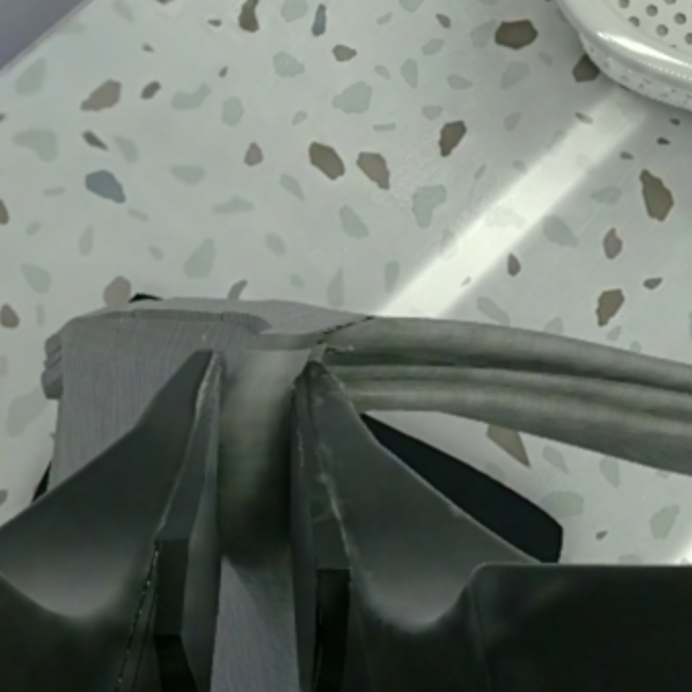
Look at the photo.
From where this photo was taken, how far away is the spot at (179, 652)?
Looks like 82 millimeters.
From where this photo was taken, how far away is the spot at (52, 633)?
Looks like 44 millimeters.
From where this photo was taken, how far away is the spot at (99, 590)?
Looks like 67 millimeters.
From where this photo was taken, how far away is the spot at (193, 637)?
Looks like 88 millimeters.
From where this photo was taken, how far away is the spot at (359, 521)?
Looks like 90 millimeters.
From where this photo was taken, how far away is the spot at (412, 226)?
Looks like 483 millimeters.
